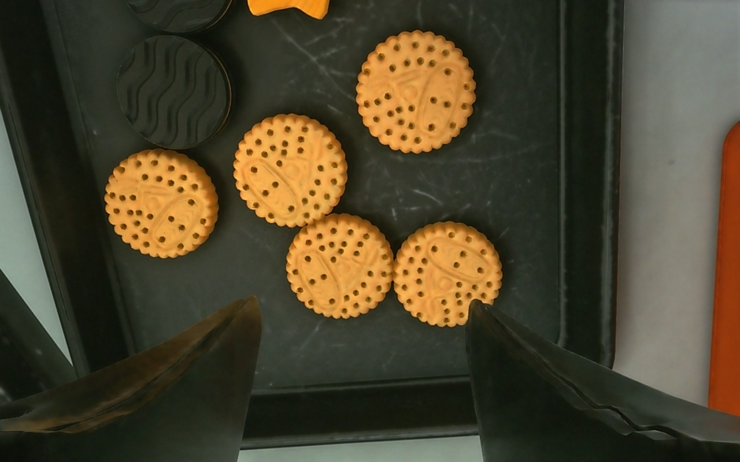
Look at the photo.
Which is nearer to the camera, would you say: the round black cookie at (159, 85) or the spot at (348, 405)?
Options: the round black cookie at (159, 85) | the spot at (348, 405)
the round black cookie at (159, 85)
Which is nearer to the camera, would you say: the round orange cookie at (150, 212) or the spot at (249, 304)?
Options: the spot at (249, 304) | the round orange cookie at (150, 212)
the spot at (249, 304)
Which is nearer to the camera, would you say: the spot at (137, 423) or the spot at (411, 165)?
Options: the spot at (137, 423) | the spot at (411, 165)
the spot at (137, 423)
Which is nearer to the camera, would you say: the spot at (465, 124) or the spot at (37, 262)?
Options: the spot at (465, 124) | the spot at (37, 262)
the spot at (465, 124)
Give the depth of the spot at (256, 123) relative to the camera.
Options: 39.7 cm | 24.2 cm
24.2 cm
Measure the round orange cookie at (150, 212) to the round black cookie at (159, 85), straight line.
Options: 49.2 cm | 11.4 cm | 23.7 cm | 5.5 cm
5.5 cm
